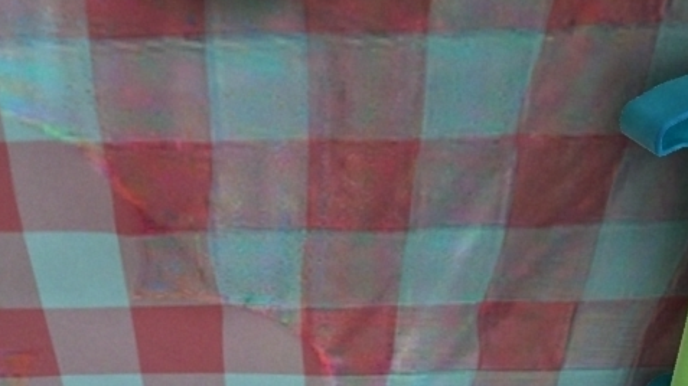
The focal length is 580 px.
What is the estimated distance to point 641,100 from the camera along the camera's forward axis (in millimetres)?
168

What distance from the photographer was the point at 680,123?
158mm

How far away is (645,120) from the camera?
6.37 inches

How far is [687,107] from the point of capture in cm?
15.6

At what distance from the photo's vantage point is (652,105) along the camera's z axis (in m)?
0.16

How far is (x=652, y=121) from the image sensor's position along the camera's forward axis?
0.522 feet

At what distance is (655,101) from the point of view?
0.539 feet

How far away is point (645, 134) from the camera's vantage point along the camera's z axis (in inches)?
6.34
